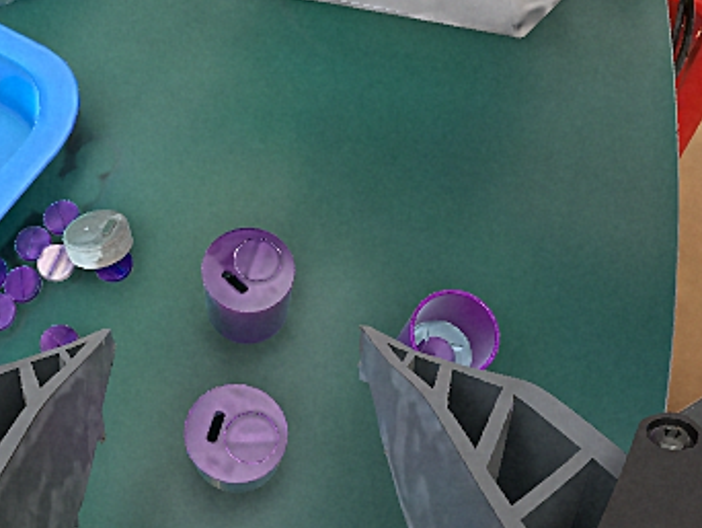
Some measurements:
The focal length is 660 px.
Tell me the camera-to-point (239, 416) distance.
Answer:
about 17.5 centimetres
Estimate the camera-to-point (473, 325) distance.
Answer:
about 20.8 centimetres
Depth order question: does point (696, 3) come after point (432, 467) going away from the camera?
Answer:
yes
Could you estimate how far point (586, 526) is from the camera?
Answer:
about 7.2 centimetres
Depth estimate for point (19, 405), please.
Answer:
about 8.9 centimetres
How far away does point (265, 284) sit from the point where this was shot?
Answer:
about 19.1 centimetres
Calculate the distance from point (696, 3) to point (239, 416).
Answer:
about 92.6 centimetres
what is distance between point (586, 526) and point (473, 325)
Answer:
about 13.7 centimetres
